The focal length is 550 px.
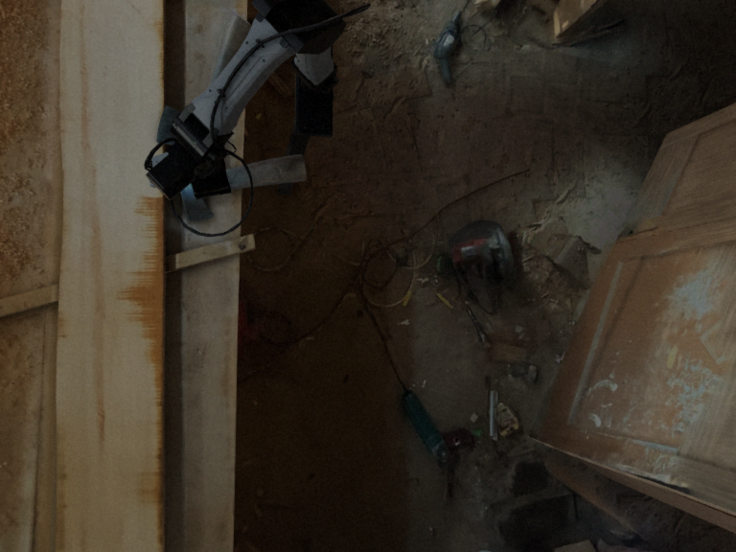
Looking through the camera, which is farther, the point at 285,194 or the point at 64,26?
the point at 285,194

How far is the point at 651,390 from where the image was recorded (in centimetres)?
165.1

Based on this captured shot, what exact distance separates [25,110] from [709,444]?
1744mm

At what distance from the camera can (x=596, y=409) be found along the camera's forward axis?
1830mm

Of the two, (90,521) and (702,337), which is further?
(702,337)

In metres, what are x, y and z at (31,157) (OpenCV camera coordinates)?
(-0.681, -0.239, 1.117)

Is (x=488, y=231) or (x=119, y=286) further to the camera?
(x=488, y=231)

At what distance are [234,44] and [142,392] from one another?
0.75 metres

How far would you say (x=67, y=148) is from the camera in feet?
3.56

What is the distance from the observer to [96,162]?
109.5 cm

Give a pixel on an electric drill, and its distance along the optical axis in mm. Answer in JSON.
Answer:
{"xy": [447, 39], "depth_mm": 2249}

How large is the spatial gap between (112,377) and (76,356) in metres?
0.08

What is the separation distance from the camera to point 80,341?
106.3 cm

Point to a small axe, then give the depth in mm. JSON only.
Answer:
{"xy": [262, 172], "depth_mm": 1184}

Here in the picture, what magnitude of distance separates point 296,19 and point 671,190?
178.2cm

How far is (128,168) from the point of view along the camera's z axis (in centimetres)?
110.7

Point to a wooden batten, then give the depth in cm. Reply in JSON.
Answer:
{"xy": [215, 254], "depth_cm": 116.1}

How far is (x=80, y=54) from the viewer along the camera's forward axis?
1103mm

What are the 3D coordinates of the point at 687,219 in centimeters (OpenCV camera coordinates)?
(109.6, -19.2, 189.4)

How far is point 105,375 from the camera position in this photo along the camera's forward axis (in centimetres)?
106.8
